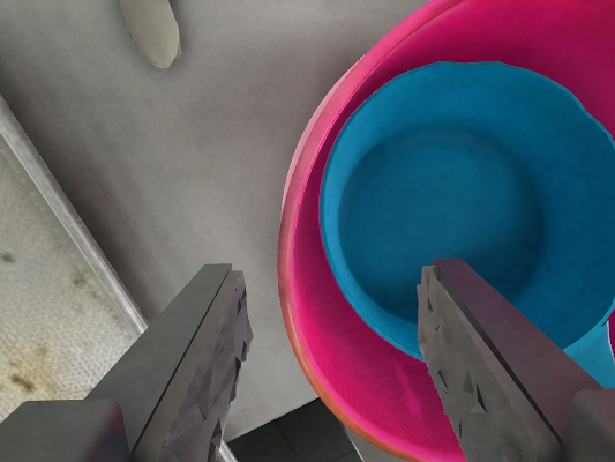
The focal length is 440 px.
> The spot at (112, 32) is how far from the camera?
Somewhere near 0.148 meters.
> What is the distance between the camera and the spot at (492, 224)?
Looks like 0.160 meters.
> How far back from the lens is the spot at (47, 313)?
About 0.167 meters from the camera.
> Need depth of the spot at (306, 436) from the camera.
Roughly 1.041 meters.
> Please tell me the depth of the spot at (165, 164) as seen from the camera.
0.162 meters.
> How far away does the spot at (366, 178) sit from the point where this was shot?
About 0.163 meters from the camera.
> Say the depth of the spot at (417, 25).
Depth: 0.080 meters.
